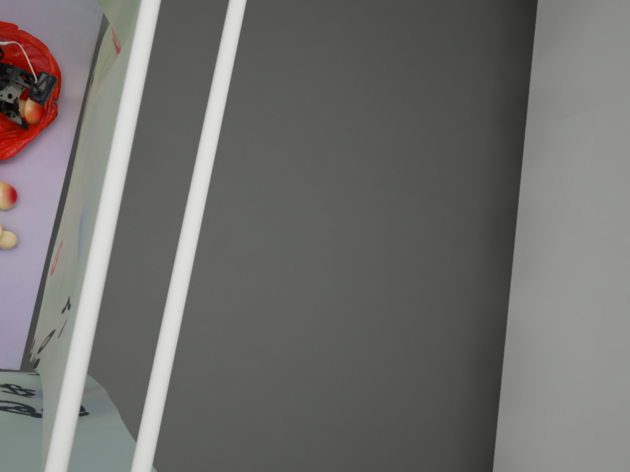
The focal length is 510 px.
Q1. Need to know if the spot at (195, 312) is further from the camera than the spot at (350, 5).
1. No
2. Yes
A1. 1.

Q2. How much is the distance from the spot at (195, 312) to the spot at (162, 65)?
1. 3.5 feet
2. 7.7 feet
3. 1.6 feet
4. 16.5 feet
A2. 1.

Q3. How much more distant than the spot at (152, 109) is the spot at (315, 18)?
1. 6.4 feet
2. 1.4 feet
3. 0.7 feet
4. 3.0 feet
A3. 2.

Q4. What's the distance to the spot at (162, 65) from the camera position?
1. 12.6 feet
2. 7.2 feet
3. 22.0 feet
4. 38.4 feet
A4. 2.

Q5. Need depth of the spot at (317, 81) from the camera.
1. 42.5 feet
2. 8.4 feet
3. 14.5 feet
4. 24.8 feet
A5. 2.

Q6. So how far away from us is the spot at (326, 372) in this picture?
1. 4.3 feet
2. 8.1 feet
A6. 2.

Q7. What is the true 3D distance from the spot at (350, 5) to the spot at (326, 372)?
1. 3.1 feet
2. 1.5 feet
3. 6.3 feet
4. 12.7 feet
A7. 3.

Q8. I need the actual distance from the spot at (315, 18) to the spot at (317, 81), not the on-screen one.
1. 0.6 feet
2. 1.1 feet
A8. 2.

